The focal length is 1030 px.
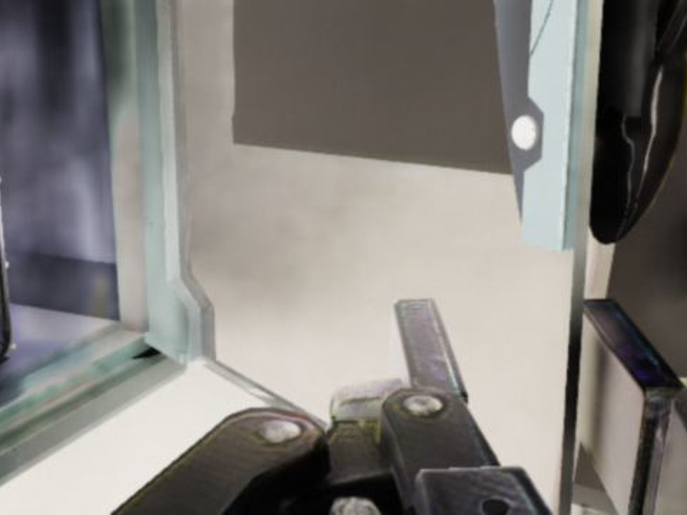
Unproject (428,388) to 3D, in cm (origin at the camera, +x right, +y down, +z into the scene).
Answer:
(1.1, 1.7, 13.5)

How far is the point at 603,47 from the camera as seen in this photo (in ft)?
0.540

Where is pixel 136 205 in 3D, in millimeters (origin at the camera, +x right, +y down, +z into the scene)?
(-57, -14, 280)

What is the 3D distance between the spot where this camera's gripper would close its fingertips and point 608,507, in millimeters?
774

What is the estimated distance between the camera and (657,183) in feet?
0.543

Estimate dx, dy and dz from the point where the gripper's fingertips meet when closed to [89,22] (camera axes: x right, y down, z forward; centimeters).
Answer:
(-9.7, -8.2, 10.6)

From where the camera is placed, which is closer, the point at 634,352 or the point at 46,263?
the point at 634,352

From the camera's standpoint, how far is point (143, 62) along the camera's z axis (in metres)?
0.263

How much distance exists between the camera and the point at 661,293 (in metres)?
1.035

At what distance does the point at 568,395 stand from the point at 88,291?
0.175 metres

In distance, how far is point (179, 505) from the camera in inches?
4.25

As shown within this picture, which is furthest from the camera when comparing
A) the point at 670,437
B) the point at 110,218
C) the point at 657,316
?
the point at 657,316

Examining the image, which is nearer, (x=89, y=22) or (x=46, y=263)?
(x=89, y=22)

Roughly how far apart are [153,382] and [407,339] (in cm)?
14.2

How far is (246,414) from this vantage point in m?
0.128

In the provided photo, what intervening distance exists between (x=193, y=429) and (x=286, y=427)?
226mm

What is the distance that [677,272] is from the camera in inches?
40.28

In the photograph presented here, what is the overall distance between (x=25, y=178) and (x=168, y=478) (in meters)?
0.214

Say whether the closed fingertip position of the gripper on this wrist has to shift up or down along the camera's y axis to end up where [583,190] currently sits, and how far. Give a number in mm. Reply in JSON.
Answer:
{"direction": "up", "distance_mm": 27}

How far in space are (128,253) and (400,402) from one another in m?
0.170

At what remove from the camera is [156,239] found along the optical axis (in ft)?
0.892

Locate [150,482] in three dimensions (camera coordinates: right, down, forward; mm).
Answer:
(-21, 25, 112)

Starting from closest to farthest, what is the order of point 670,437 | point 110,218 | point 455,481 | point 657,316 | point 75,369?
1. point 455,481
2. point 670,437
3. point 75,369
4. point 110,218
5. point 657,316

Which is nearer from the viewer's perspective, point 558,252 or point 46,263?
point 558,252

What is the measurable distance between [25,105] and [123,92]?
0.044m

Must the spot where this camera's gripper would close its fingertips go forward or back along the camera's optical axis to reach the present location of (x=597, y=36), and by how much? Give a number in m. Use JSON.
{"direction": "back", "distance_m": 0.024}

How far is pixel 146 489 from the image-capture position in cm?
11.1
